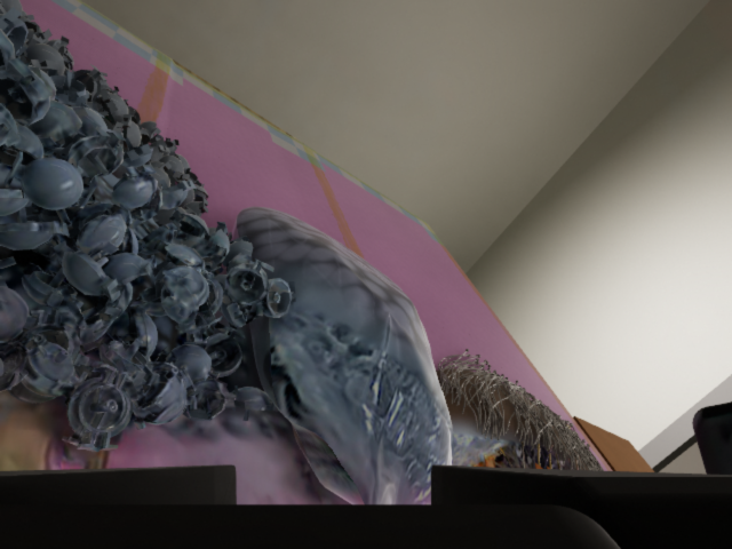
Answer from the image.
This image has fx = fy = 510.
Relative to the jaws, the side-to-side position of the point at column 363, row 378 is 0.6 centimetres to the right.
To face the point at column 111, row 291 head-on, the arm should shift in its camera frame up.
With respect to the gripper tips, the lateral displacement of the point at column 386, row 342 is 1.9 centimetres to the right.
